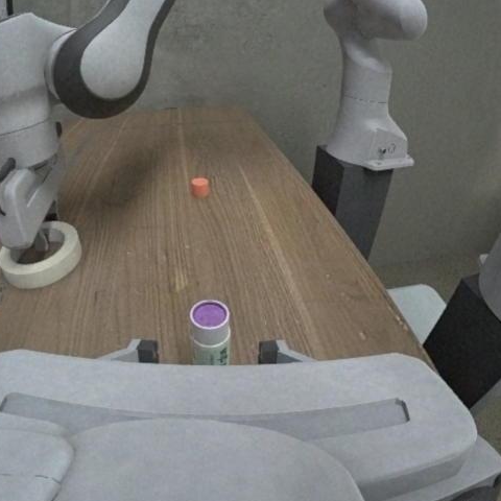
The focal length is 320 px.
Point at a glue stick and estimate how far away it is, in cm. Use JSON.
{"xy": [206, 338], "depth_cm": 19.4}
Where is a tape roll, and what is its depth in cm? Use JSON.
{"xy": [9, 266], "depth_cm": 33.8}
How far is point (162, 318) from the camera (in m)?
0.314
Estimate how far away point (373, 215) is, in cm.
73.4
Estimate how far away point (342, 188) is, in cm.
67.4
